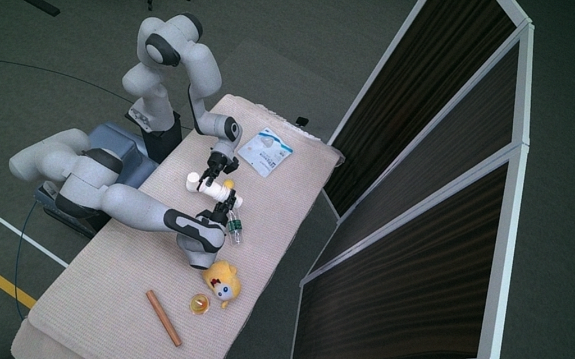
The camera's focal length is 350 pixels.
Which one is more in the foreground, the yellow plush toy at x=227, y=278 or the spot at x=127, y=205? the spot at x=127, y=205
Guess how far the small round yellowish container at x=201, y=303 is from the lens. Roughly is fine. 4 feet
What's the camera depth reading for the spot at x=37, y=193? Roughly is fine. 6 feet
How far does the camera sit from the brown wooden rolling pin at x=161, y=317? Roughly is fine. 4 feet
